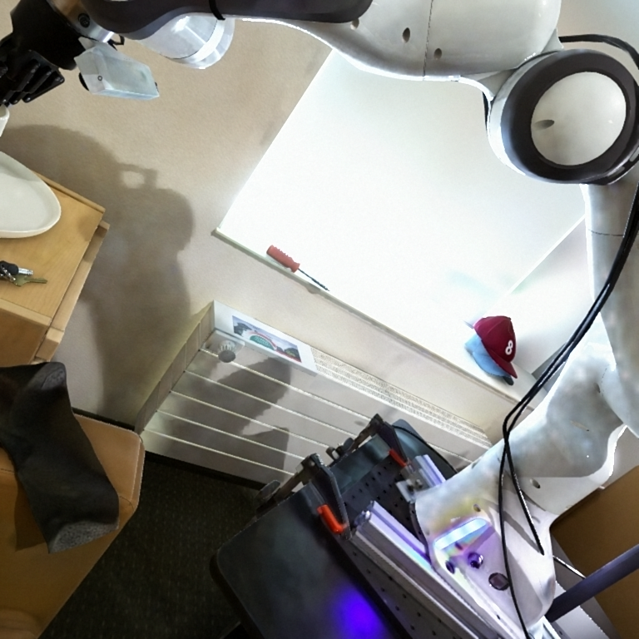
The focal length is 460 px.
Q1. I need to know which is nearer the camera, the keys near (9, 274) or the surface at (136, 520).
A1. The keys near (9, 274)

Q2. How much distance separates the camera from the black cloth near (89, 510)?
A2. 46.0 centimeters

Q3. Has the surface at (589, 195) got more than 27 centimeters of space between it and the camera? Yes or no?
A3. Yes

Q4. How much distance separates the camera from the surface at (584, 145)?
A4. 36.3 centimeters

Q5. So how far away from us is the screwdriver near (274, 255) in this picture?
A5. 111.0 centimeters

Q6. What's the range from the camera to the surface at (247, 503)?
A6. 153.5 centimeters

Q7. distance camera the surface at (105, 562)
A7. 112.3 centimeters

